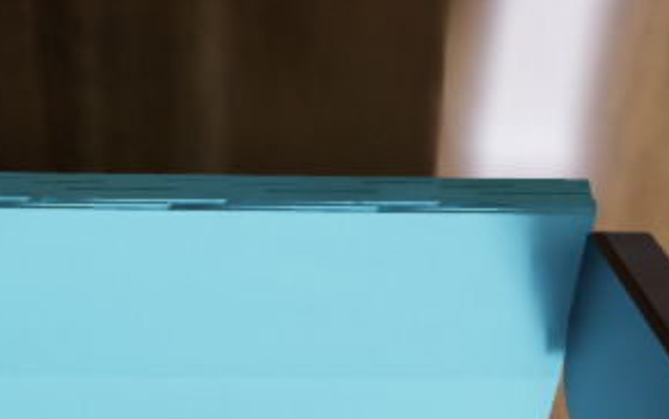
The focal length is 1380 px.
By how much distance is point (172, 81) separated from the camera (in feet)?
0.595

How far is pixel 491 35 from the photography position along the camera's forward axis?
180 millimetres

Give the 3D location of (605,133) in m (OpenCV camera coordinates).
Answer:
(0.037, -0.010, 0.192)

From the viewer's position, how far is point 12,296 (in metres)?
0.149

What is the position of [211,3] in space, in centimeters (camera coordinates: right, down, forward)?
(-1.6, -2.6, 17.4)

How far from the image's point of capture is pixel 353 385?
0.525 feet

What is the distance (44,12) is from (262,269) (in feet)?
0.164

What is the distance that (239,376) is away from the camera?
15.8 centimetres

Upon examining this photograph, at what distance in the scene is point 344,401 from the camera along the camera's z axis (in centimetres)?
16.2

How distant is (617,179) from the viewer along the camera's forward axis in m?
0.197

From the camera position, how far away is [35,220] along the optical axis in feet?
0.465

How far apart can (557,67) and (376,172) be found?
0.029 meters

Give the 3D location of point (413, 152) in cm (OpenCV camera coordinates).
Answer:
(1.1, -0.8, 19.1)

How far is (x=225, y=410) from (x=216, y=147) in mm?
42

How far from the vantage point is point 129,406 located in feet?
0.525
